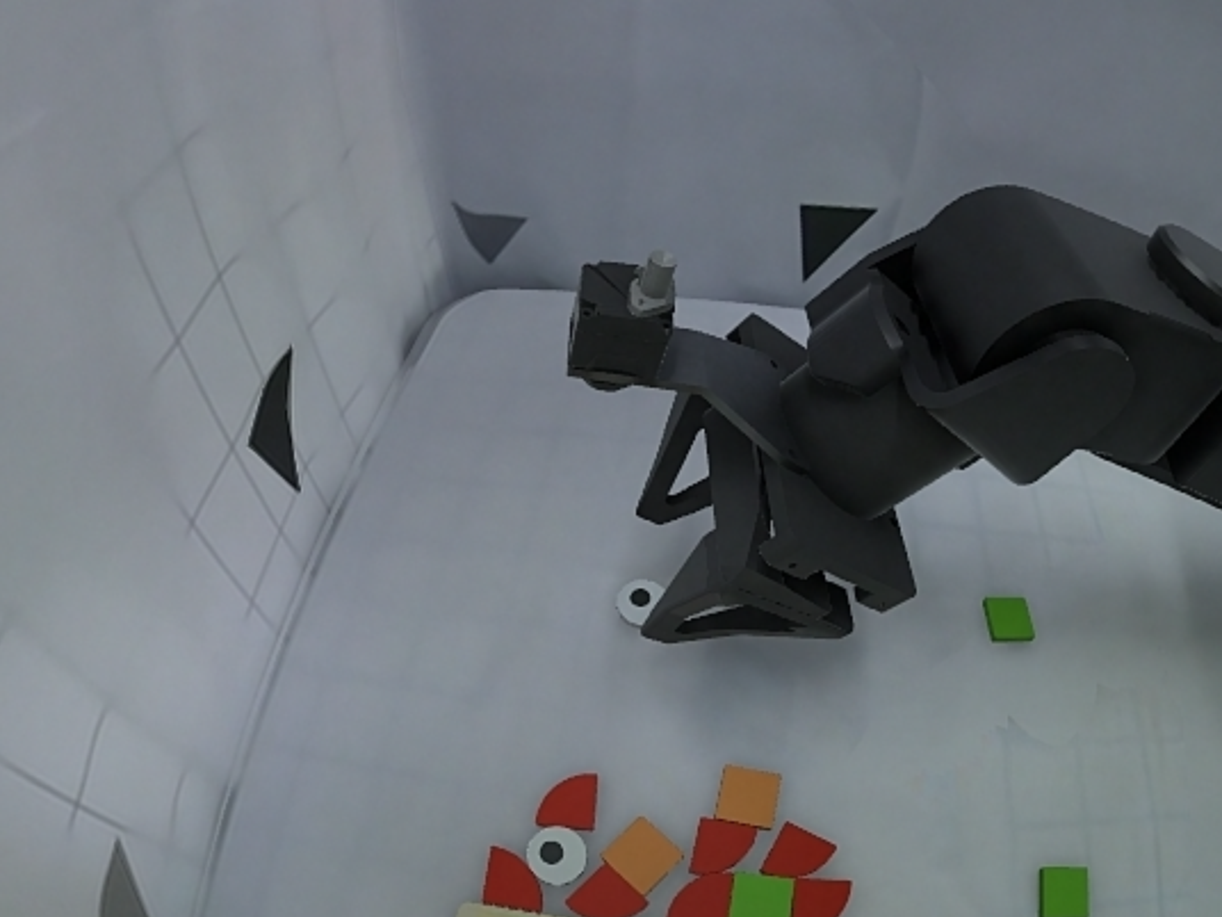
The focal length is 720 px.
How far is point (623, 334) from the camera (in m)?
0.18
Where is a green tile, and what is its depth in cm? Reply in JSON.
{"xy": [1013, 621], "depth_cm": 35.3}
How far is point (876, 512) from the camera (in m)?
0.23
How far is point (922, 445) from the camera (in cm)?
20.5
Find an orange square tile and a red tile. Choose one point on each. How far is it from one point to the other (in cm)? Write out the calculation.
Orange square tile: at (751, 799), depth ≈ 29.2 cm
Red tile: at (582, 801), depth ≈ 28.6 cm
Offset in the image plane ≈ 7.1 cm
Depth offset = 29.2 - 28.6 = 0.6 cm
Distance = sqrt(offset in the image plane^2 + depth offset^2) = sqrt(7.1^2 + 0.6^2) = 7.1 cm
